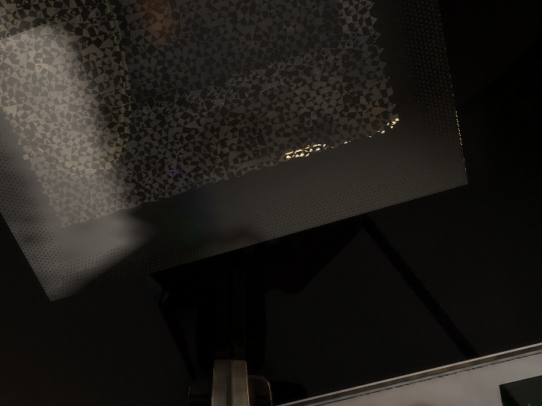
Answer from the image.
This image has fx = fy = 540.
Question: For point (79, 397) and point (462, 124), whose distance to the camera is larger?
[1] point (79, 397)
[2] point (462, 124)
Answer: [1]

Question: How much further away from here is point (500, 385) than point (412, 237)?
[1] 2.7 centimeters
[2] 0.7 centimeters
[3] 1.4 centimeters
Answer: [1]

Question: Point (243, 405) or point (502, 369), farther from camera?
[1] point (502, 369)
[2] point (243, 405)
Answer: [1]

Question: At what distance from the camera does point (467, 223) appear?
[1] 16.0 centimeters
[2] 8.5 centimeters
Answer: [1]

Question: How long would a straight line from point (243, 405) to point (462, 124) be?
[1] 5.8 centimeters
[2] 3.5 centimeters
[3] 15.7 centimeters
[4] 9.5 centimeters
Answer: [4]

